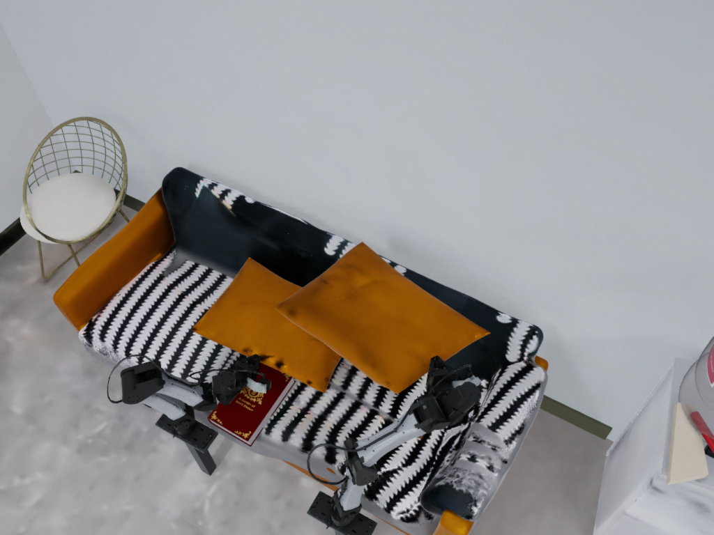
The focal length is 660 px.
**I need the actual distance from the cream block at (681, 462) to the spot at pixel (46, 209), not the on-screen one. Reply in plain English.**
The distance separating the cream block at (681, 462) and the spot at pixel (46, 209) is roughly 2.54 m.

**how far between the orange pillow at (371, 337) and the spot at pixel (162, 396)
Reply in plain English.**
The orange pillow at (371, 337) and the spot at pixel (162, 396) are 0.70 m apart.

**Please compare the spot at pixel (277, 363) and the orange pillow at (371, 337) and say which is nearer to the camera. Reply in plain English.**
The spot at pixel (277, 363) and the orange pillow at (371, 337) differ in depth, and the closer of them is the orange pillow at (371, 337).

